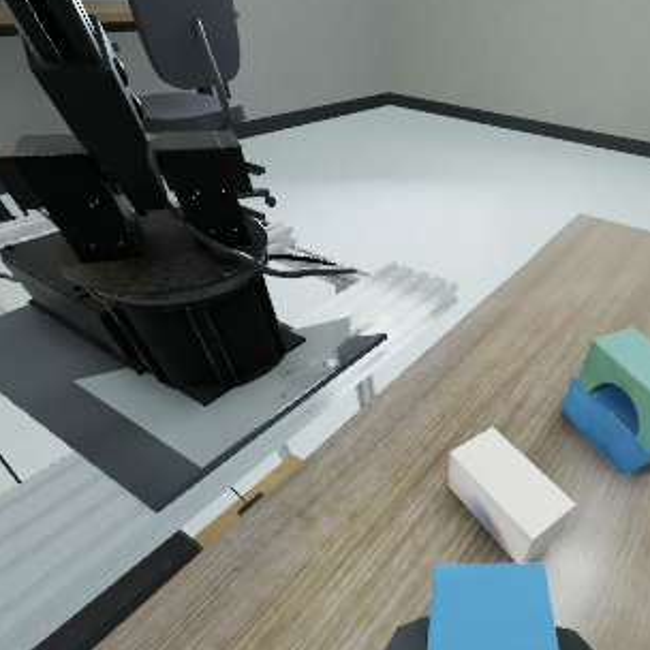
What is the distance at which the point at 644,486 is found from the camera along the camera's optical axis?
0.532 feet

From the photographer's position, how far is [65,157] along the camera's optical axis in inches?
9.96

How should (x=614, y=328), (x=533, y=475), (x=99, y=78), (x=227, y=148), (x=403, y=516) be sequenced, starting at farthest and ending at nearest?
1. (x=614, y=328)
2. (x=227, y=148)
3. (x=99, y=78)
4. (x=403, y=516)
5. (x=533, y=475)

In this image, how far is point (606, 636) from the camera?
4.31 inches

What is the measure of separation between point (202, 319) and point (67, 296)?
0.364 ft

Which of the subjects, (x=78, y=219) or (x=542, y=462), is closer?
(x=542, y=462)

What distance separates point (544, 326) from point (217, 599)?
289 millimetres

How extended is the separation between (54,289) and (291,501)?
218 millimetres

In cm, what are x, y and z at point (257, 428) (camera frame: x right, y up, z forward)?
(-3.6, -6.8, 25.8)

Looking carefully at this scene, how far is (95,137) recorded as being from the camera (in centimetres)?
24.0

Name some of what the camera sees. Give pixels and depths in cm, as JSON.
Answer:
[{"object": "natural wood block", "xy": [514, 522], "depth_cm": 13.9}, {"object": "green block", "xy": [633, 360], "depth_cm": 16.7}]

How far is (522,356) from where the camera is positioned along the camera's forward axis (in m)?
0.275

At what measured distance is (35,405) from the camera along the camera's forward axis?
31.0 centimetres

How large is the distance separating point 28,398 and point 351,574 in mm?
242

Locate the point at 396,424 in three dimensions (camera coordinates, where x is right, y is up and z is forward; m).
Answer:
(0.045, -0.063, 0.240)

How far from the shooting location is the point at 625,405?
179 millimetres

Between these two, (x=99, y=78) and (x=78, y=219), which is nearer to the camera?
(x=99, y=78)

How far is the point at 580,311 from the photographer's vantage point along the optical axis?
312mm
